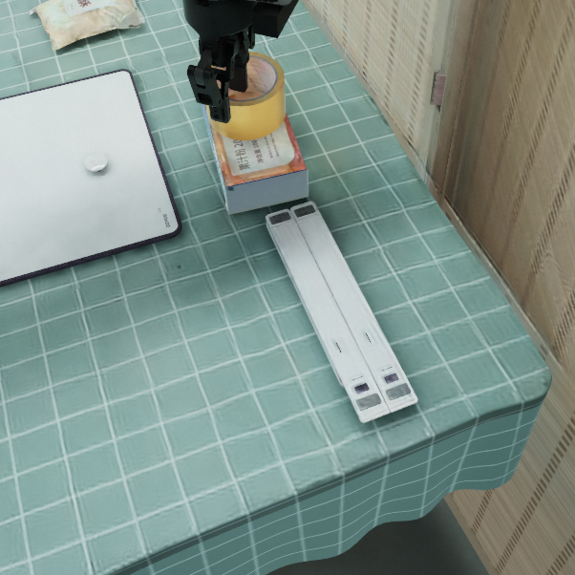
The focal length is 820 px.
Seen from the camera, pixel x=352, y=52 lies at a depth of 1.11 meters.
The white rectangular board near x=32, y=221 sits 0.95 meters from the camera.
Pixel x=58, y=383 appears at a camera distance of 0.84 meters.
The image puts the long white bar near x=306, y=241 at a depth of 0.91 meters.
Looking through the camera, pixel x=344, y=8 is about 1.09 meters away.
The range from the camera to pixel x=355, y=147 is 1.01 meters.
